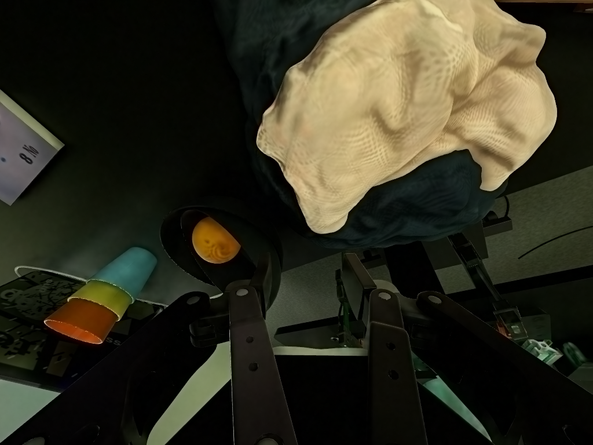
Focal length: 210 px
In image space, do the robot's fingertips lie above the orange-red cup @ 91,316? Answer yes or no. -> Yes
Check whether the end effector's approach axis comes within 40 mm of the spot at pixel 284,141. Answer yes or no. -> No
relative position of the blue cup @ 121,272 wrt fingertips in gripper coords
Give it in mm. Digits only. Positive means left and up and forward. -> 301, -116, 183
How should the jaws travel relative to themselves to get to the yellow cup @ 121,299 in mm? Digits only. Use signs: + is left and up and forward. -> 290, -151, 157
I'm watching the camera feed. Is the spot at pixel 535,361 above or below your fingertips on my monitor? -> Below
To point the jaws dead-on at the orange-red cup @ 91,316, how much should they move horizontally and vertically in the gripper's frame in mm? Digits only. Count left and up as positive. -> 301, -150
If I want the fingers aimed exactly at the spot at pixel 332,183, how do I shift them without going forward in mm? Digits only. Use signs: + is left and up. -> -19, 50
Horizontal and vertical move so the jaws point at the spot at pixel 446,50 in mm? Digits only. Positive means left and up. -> -74, 124
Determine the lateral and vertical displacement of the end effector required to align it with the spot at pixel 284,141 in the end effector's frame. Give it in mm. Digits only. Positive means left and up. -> 15, 79
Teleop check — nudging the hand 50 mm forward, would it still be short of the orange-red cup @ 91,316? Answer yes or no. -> Yes
